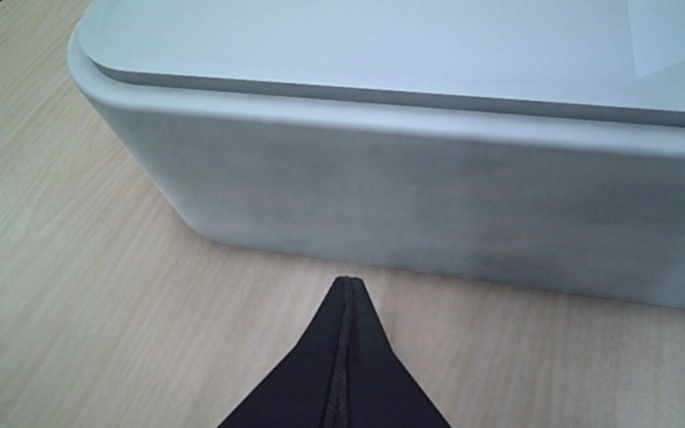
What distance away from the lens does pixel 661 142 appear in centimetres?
7.6

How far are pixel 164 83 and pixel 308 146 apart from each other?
1.48 inches

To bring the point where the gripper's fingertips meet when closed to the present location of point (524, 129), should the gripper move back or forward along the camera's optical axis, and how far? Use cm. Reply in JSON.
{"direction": "back", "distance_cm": 2.2}

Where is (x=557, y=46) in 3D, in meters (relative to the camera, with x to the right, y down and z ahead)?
(0.048, -0.037, 0.085)

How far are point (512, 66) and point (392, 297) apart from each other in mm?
88

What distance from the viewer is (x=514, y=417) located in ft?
0.399

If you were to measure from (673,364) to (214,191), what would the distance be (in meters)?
0.158

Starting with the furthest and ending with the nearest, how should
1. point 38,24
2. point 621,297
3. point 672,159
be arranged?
1. point 38,24
2. point 621,297
3. point 672,159

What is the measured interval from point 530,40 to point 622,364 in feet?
0.358

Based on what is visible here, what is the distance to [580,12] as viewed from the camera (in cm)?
9.0

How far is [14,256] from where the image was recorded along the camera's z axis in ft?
0.531

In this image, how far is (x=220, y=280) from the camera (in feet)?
0.492

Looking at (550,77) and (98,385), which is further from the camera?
(98,385)

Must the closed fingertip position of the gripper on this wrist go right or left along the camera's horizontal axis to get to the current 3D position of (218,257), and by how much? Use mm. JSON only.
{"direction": "left", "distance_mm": 51}

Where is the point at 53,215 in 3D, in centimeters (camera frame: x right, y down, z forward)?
(-12.8, 0.1, 17.0)

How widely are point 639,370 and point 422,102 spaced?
11.7 cm

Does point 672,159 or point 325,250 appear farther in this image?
point 325,250

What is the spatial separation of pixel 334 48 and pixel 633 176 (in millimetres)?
72

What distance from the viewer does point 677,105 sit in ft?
0.244

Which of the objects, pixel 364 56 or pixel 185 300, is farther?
pixel 185 300

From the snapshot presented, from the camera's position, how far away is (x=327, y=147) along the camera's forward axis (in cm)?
9.1

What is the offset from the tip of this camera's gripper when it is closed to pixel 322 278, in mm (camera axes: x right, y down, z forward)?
(-9, 3, 46)

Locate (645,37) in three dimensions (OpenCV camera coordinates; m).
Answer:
(0.067, -0.039, 0.084)

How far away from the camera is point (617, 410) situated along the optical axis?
0.395 ft

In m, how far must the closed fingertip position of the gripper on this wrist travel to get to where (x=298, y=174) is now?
0.035

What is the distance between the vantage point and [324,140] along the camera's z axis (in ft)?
0.293

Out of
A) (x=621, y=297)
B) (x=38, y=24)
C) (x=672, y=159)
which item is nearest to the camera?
(x=672, y=159)
